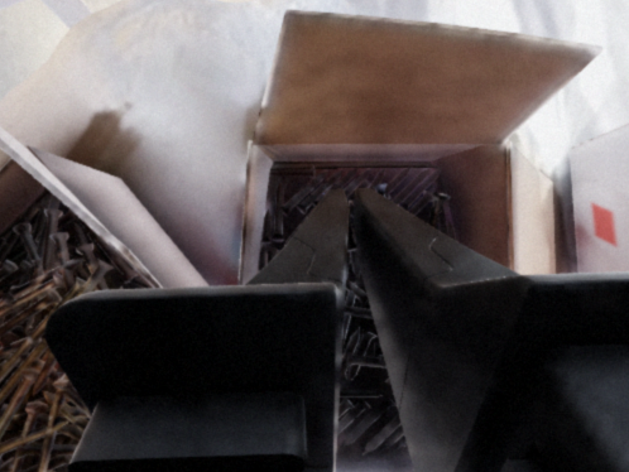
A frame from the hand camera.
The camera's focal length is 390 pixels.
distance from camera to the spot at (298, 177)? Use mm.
158
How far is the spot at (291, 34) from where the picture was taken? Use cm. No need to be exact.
9
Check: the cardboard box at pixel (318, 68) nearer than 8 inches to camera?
Yes
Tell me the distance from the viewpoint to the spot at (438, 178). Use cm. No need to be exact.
16
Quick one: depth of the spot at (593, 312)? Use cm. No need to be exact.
4
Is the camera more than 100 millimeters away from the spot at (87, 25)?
Yes
